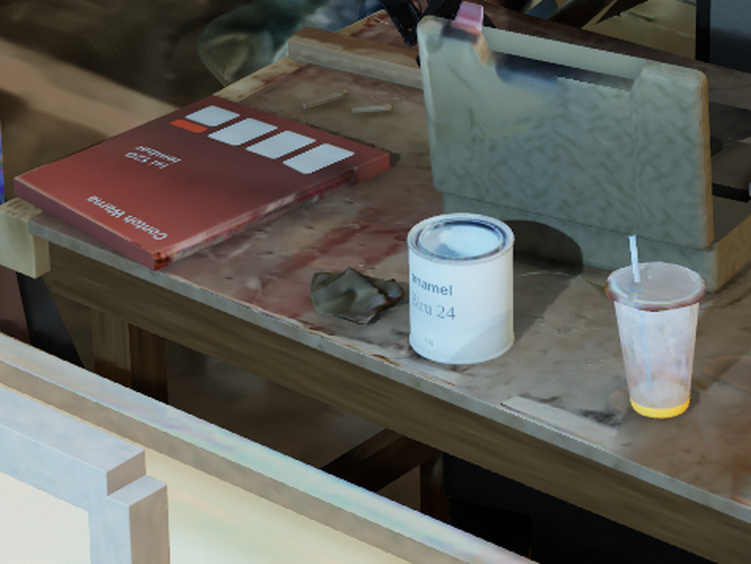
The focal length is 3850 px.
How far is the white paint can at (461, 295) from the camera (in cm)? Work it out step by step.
Actual size ≈ 16.1 cm
Endpoints: (461, 213), (461, 363)
Size in pixels = 363 - 213 = 150 px
Distance from the camera = focal length · actual size / size in pixels = 3850 · 16.1 / 150 = 413.2 cm
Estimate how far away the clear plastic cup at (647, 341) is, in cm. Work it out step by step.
Actual size ≈ 15.3 cm
Endpoints: (636, 411), (660, 261)
Size in pixels = √((660 - 636)² + (411 - 261)²) = 152 px
Distance from the camera = focal length · actual size / size in pixels = 3850 · 15.3 / 152 = 387.5 cm
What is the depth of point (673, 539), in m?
3.857
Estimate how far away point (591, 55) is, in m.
3.974
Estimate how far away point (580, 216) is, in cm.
411.2
